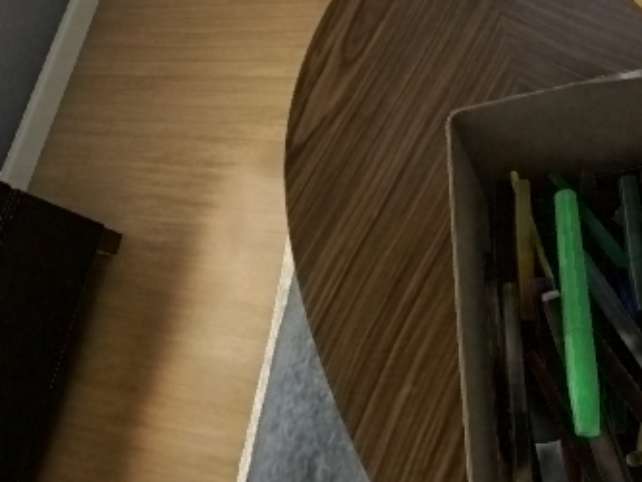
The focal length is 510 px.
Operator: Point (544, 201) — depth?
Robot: 9.6 inches, roughly.
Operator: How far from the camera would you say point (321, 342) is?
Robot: The camera is 13.2 inches from point (321, 342).
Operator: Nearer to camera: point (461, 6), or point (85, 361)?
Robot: Looks like point (461, 6).
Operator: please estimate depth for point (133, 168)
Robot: Close to 72.8 inches.
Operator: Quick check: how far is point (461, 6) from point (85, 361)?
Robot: Roughly 62.7 inches.
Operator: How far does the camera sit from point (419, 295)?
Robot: 12.4 inches or so.
